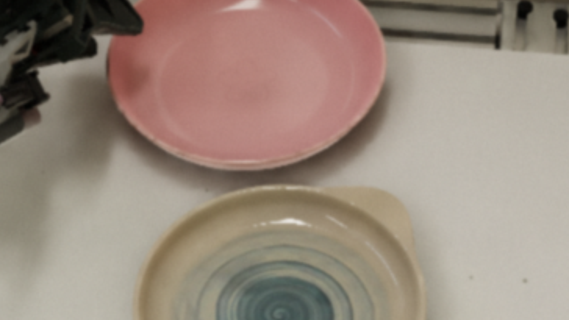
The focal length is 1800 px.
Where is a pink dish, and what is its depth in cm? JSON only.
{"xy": [257, 30], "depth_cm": 134.1}
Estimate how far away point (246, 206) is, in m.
1.212
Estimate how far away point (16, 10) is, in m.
1.182
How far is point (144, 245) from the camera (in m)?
1.217
